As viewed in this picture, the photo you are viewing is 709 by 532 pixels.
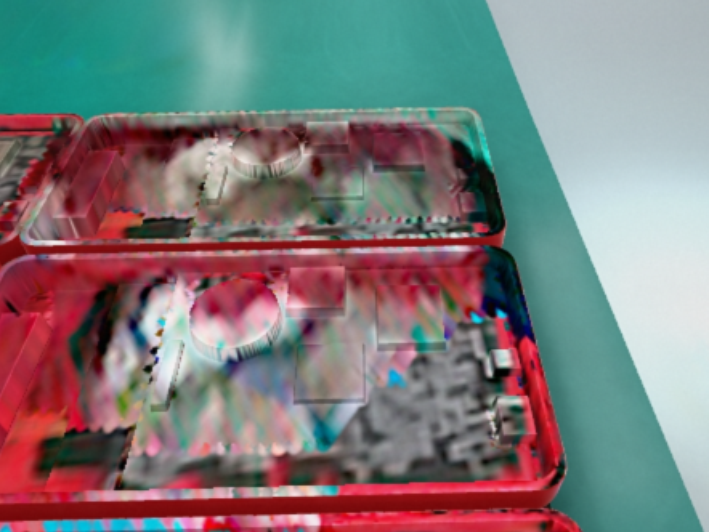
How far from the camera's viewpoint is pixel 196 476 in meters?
0.119

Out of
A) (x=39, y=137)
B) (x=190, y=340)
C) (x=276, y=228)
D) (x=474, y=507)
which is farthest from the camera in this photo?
(x=39, y=137)

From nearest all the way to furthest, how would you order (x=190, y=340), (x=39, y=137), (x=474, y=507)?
1. (x=474, y=507)
2. (x=190, y=340)
3. (x=39, y=137)

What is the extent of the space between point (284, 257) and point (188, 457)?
0.054 metres

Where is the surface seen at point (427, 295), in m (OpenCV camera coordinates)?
(0.017, 0.007, 0.148)

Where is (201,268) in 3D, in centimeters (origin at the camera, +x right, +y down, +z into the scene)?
(-3.8, 0.1, 15.8)

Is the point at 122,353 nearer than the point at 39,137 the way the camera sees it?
Yes

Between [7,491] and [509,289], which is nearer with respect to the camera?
[7,491]

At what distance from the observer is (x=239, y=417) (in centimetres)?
12.8

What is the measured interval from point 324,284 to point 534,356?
5.1 cm

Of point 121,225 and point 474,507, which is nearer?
point 474,507

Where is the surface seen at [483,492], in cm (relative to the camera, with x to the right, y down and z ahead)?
(2.3, 4.1, 11.1)

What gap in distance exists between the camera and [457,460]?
0.120m

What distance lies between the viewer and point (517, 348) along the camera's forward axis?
0.139 meters

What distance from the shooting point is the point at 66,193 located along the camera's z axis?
180mm

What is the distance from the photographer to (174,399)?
0.132m

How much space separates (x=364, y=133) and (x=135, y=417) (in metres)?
0.113

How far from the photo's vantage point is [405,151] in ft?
0.623

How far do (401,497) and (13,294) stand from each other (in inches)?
4.25

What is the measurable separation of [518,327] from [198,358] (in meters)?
0.072

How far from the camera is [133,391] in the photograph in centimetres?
13.7

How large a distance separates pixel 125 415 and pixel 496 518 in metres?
0.078

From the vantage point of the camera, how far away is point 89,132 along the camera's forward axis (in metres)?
0.199
